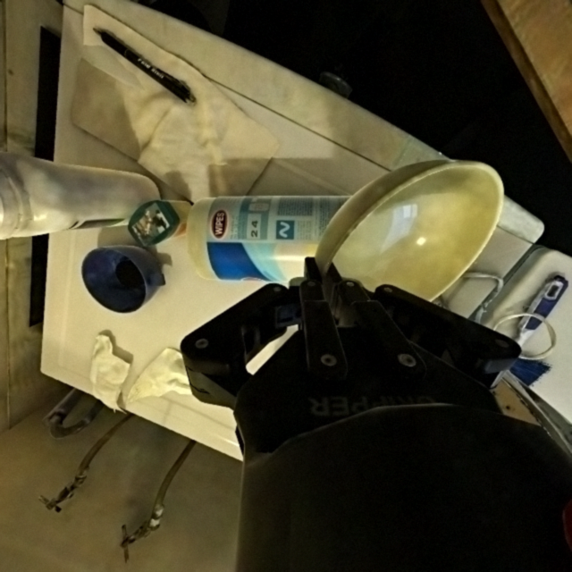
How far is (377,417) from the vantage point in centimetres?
4.1

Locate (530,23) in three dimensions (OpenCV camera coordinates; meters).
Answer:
(0.387, -0.415, 0.376)

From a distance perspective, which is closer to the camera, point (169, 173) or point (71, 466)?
point (169, 173)

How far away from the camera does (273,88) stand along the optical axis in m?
0.296

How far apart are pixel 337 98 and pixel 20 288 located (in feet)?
2.308

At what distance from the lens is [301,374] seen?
77 millimetres

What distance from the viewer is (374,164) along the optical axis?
31.1 centimetres

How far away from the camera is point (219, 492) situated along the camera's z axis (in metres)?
0.697

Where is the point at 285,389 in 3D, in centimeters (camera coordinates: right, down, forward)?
(0.0, 3.2, 7.3)

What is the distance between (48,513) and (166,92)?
892 mm

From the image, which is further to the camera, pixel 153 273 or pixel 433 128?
pixel 433 128

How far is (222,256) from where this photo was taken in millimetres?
269

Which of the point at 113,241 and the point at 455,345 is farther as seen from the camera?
the point at 113,241

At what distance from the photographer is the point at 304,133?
30.9 cm

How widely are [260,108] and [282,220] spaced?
0.549 ft

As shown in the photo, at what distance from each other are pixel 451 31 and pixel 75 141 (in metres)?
1.480

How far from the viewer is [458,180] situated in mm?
157

